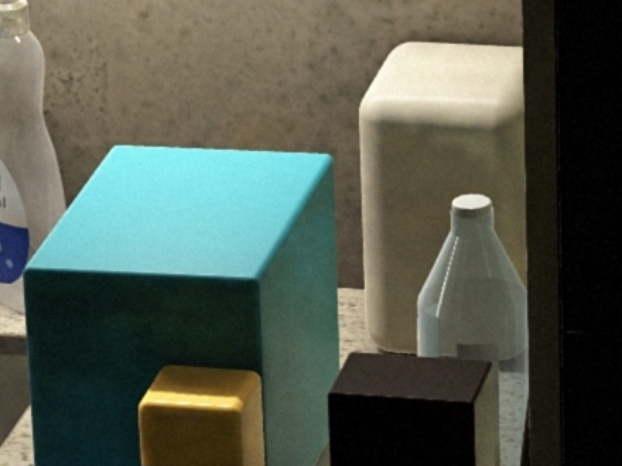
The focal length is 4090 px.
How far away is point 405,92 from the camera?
2994mm

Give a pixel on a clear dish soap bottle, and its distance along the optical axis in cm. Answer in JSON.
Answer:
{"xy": [13, 96], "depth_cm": 310.8}

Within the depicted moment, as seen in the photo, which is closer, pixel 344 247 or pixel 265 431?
pixel 265 431

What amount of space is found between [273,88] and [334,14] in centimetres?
8.1

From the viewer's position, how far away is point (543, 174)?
2364 millimetres

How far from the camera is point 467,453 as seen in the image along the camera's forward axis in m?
2.582

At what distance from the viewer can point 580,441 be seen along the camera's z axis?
93.69 inches

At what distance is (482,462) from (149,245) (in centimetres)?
27.1

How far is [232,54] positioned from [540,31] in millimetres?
832

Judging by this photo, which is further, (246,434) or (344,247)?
(344,247)

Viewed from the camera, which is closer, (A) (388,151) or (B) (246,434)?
(B) (246,434)

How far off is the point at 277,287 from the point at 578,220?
407mm

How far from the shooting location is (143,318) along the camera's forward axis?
2666 millimetres

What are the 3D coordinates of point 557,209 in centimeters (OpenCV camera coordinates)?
(14.3, -1.4, 237.2)

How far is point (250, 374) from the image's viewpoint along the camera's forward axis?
2.643m

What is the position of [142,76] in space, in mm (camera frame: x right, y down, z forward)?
(-131, -121, 3165)

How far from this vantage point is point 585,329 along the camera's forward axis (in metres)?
2.357

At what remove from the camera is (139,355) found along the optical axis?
8.785 feet
